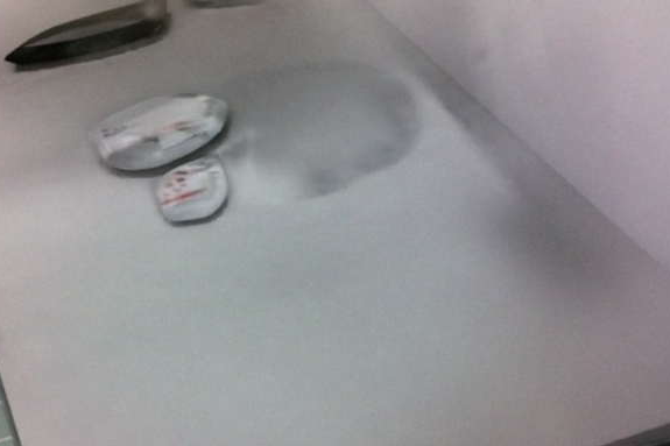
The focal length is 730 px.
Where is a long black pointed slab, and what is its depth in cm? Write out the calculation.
Pixel: (65, 41)
Edge pixels: (4, 57), (166, 13)
Size in pixels = sqrt((166 - 4)**2 + (57 - 13)**2) = 168 px
Real size ~ 22.5 cm
Depth = focal length * real size / size in pixels = 730 * 22.5 / 168 = 97.8 cm
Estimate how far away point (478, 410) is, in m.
0.71
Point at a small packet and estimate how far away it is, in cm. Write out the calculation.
Pixel: (201, 191)
Edge pixels: (158, 202), (226, 180)
Size in pixels = sqrt((226 - 158)**2 + (202 - 180)**2) = 71 px
Real size ~ 8.4 cm
Depth = focal length * real size / size in pixels = 730 * 8.4 / 71 = 86.4 cm
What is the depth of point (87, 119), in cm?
92.1
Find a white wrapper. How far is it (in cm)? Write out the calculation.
Pixel: (196, 115)
Edge pixels: (97, 154), (226, 104)
Size in pixels = sqrt((226 - 97)**2 + (154 - 104)**2) = 138 px
Real size ~ 17.3 cm
Depth = focal length * real size / size in pixels = 730 * 17.3 / 138 = 91.5 cm
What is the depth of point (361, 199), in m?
0.85
